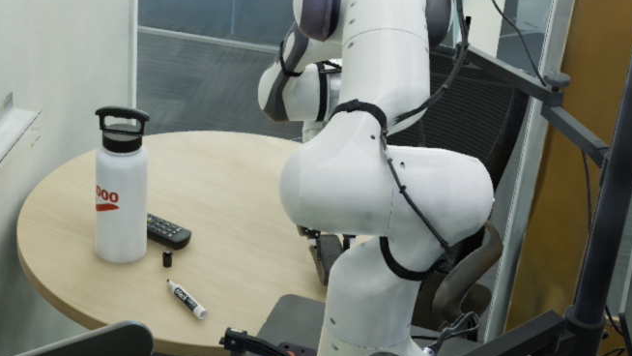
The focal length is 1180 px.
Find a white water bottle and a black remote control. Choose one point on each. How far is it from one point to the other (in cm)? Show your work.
White water bottle: at (122, 222), depth ≈ 203.6 cm
Black remote control: at (166, 234), depth ≈ 213.2 cm
Gap across the image ≈ 7.1 cm
Depth gap = 213.2 - 203.6 = 9.6 cm
Straight-line distance = √(gap across the image² + depth gap²) = √(7.1² + 9.6²) = 11.9 cm
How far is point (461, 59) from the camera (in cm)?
150.0
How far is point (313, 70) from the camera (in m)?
1.97
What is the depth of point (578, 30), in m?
2.49
